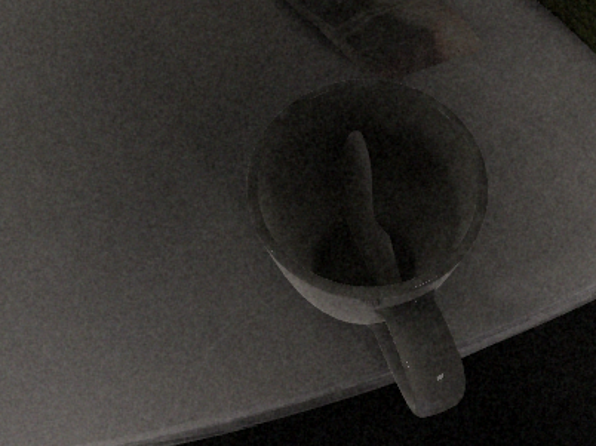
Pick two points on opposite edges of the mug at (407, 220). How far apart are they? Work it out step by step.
True size ≈ 6.7 cm
Opposite edges: (317, 306), (480, 152)
Size in pixels = √((480 − 317)² + (306 − 152)²) = 224 px
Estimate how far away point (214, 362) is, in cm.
22.4
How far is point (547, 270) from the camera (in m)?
0.210
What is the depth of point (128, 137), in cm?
28.0
